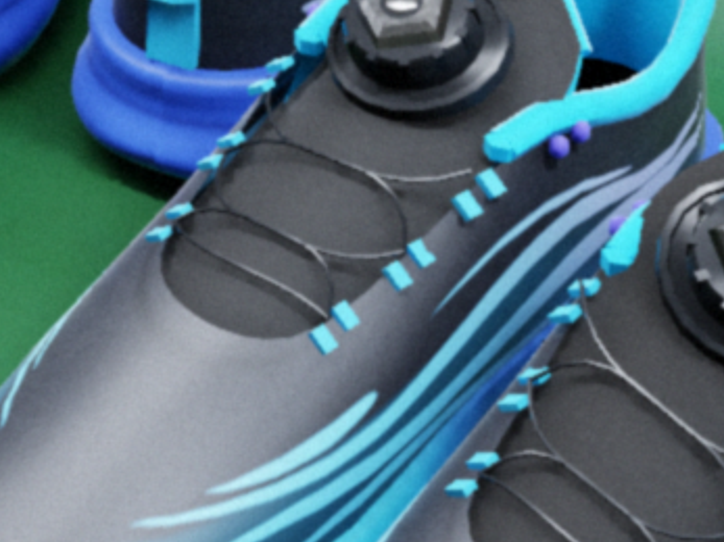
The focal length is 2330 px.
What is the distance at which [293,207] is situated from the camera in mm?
530

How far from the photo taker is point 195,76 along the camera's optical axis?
63.7cm

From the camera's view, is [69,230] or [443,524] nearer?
[443,524]

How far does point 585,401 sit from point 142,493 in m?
0.097

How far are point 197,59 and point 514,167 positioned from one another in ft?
0.460

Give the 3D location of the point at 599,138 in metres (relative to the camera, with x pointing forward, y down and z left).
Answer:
(0.546, -0.031, -0.056)

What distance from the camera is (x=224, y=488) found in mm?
503

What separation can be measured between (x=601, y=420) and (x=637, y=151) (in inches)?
4.25

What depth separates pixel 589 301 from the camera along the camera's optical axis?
19.51 inches

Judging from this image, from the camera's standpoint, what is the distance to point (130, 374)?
51.5cm

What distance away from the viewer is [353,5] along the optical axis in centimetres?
54.0

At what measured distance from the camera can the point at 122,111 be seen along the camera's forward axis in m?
0.650

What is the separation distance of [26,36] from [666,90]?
0.217m

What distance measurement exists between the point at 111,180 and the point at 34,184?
0.072ft

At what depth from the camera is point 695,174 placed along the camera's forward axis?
500 millimetres

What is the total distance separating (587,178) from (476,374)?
0.053 meters

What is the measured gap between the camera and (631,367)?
48.0 centimetres

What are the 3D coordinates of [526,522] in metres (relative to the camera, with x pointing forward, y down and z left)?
(0.471, 0.051, -0.033)

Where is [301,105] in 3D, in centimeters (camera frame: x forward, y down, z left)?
(55.1, -3.9, 1.4)
